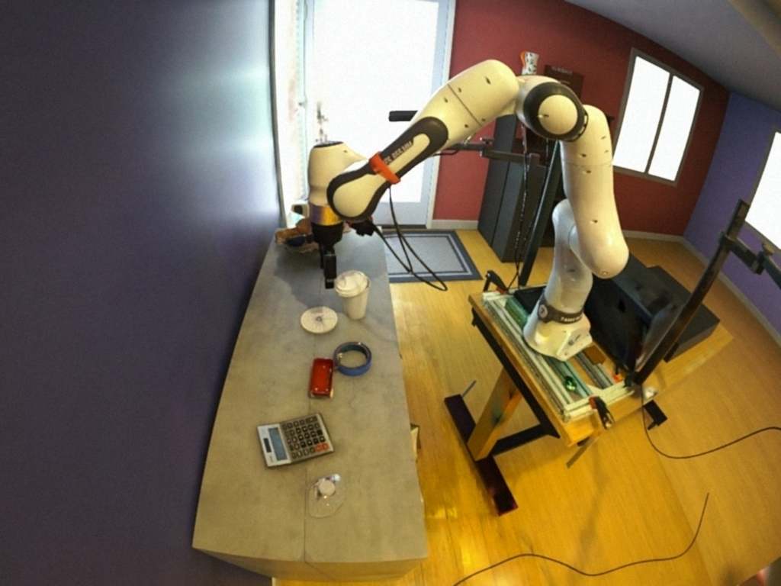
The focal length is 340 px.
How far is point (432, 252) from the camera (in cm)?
269.7
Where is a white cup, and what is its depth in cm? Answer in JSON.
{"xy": [355, 307], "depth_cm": 93.1}
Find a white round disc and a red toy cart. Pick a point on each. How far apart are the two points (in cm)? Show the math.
White round disc: at (317, 322), depth ≈ 93.8 cm
Red toy cart: at (319, 388), depth ≈ 74.7 cm
Gap across the image ≈ 14.2 cm
Depth gap = 93.8 - 74.7 = 19.1 cm
Total distance = sqrt(gap across the image^2 + depth gap^2) = sqrt(14.2^2 + 19.1^2) = 23.8 cm
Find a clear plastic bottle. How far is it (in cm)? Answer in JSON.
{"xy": [322, 504], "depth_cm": 54.1}
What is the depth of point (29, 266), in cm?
20.9
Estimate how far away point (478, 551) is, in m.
1.048
